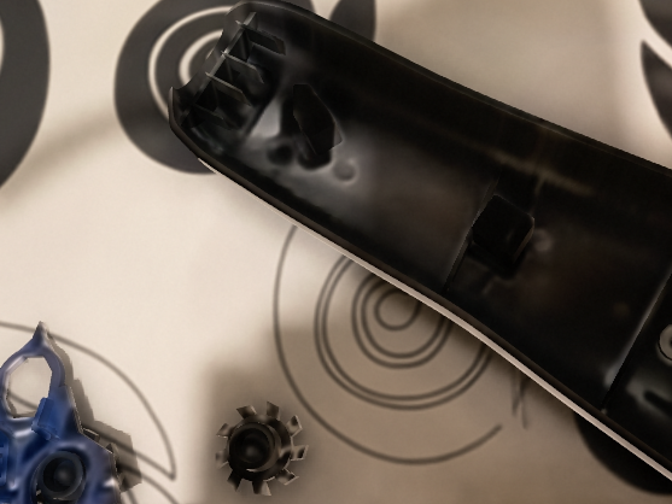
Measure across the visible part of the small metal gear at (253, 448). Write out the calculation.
True size ≈ 1.6 cm
Endpoints: (224, 448), (307, 448)
Apparent size = 307 - 224 = 83 px
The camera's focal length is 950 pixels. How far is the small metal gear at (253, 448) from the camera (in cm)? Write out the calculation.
Depth = focal length * true size / apparent size = 950 * 1.6 / 83 = 18.3 cm
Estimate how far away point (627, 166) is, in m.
0.183
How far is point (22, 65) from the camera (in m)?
0.216
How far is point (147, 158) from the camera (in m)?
0.208
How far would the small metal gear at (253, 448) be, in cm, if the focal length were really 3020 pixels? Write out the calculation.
Depth = focal length * true size / apparent size = 3020 * 1.6 / 83 = 58.2 cm
